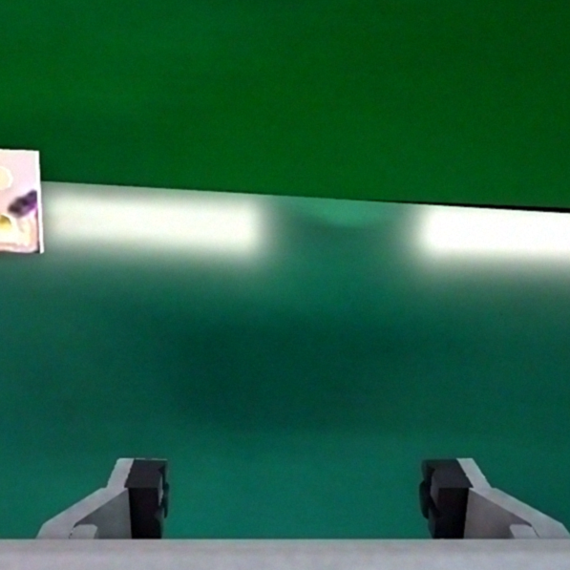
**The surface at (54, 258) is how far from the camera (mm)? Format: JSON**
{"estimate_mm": 234}

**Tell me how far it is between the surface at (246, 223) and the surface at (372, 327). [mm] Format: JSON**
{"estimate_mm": 65}

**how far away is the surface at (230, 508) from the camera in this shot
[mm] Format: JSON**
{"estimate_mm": 258}

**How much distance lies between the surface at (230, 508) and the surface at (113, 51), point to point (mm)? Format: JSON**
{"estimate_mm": 193}

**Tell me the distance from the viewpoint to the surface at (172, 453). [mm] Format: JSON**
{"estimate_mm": 252}

